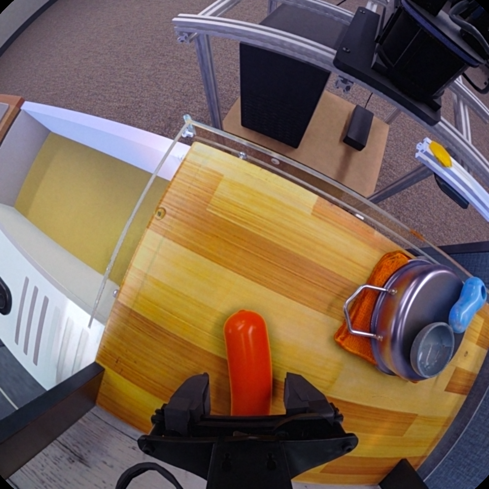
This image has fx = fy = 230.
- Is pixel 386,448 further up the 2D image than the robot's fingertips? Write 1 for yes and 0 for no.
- 0
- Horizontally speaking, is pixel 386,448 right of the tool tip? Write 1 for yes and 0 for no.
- 1
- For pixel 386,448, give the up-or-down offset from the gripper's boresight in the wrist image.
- down: 10.9 cm
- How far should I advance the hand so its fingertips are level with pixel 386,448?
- approx. 1.5 cm
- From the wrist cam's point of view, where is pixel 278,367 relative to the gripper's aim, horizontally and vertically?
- right: 2.2 cm / up: 1.1 cm
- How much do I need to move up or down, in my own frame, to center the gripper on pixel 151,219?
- up: 11.8 cm
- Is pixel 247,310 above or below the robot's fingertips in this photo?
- above
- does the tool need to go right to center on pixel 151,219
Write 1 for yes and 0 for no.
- 0
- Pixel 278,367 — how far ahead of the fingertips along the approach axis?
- approx. 1.4 cm
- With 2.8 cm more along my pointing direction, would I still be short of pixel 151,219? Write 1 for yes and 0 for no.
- 0
